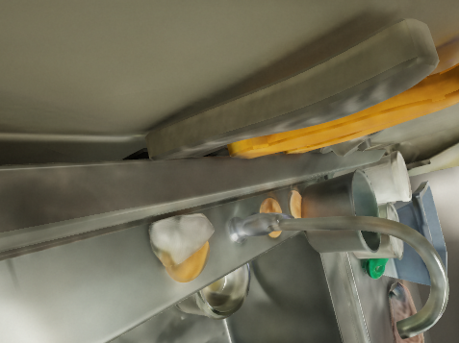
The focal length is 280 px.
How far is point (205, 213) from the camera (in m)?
0.380
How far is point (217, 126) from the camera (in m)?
0.111
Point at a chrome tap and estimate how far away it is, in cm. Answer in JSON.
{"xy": [242, 228], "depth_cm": 40.5}
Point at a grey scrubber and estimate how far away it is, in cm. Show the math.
Location: (180, 235)
Edges: (154, 251), (205, 216)
Apparent size = √((205 − 154)² + (251 − 216)²) = 62 px
Physical size ≈ 6.6 cm
Distance from the camera = focal length × physical size / apparent size = 280 × 6.6 / 62 = 29.8 cm
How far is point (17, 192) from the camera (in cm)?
10.0
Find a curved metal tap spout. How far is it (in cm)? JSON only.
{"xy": [438, 282], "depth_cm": 27.5}
